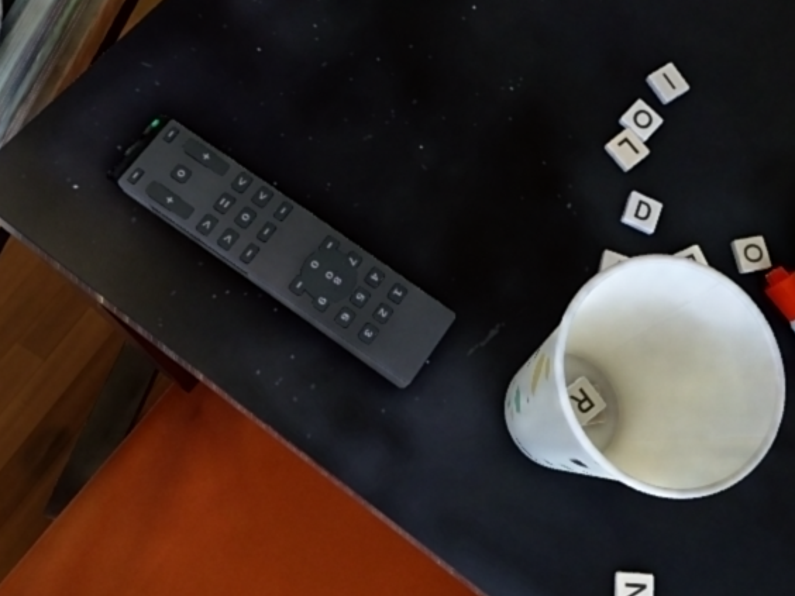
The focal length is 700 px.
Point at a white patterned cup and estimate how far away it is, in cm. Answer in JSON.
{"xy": [666, 392], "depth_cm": 32.2}
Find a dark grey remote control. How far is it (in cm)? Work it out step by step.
Position in the image: (185, 195)
Edges: (132, 144), (431, 353)
Apparent span = sqrt((431 - 132)^2 + (353 - 144)^2) = 365 px
True span ≈ 17.2 cm
Distance from the camera = focal length * true span / apparent span = 700 * 17.2 / 365 = 33.0 cm
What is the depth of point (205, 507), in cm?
73.5
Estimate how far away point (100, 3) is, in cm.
49.8
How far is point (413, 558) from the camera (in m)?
0.77
